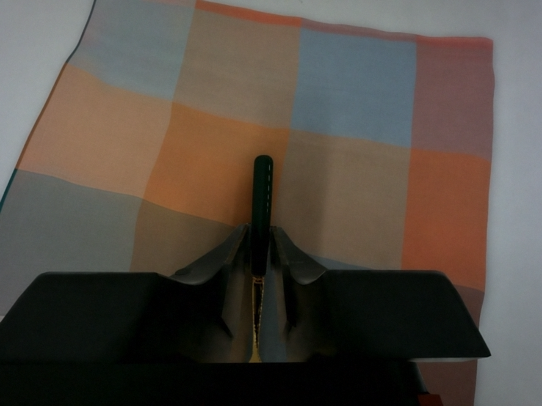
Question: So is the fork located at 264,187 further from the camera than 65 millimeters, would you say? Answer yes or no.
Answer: yes

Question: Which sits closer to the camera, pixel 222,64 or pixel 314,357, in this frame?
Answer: Pixel 314,357, it seems.

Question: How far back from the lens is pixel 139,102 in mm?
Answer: It's about 202 millimeters away.

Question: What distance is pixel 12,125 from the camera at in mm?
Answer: The depth is 203 millimeters.

